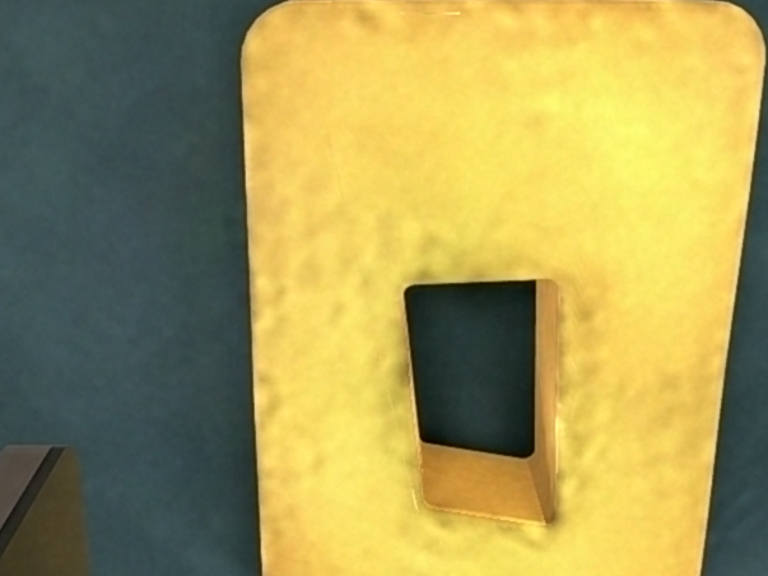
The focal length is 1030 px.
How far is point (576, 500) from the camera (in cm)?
15.9
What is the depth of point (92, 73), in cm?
16.4
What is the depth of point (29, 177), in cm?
17.0
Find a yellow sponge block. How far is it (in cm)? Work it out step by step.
Position in the image: (369, 528)
Edges: (252, 345), (728, 343)
Size in pixels = √((728 − 252)² + (345 − 343)²) = 476 px
Physical size ≈ 6.9 cm
Depth = focal length × physical size ÷ size in pixels = 1030 × 6.9 ÷ 476 = 14.9 cm
